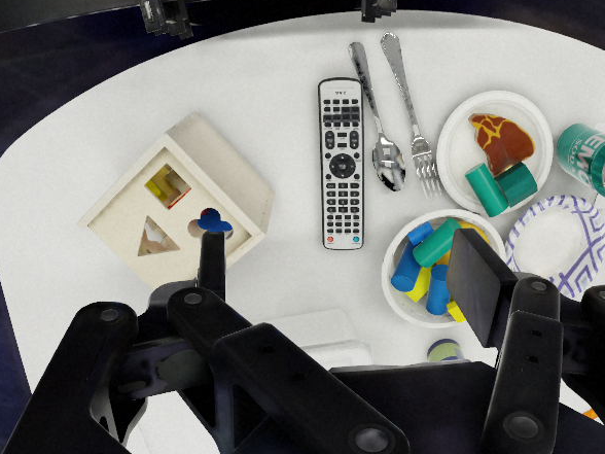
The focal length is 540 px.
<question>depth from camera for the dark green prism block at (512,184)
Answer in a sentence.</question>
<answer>The depth is 23.6 inches.</answer>
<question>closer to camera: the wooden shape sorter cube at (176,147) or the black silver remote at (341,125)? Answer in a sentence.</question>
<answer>The wooden shape sorter cube sits closer.</answer>
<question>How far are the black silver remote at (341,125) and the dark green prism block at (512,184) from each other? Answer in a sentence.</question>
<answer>The distance is about 8.4 inches.</answer>
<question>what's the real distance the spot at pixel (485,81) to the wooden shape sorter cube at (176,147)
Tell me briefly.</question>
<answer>Somewhere around 14.4 inches.</answer>
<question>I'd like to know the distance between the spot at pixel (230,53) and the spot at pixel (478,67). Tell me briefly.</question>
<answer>Best guess: 11.4 inches.</answer>
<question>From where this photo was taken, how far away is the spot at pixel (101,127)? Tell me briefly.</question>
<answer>Approximately 24.5 inches.</answer>
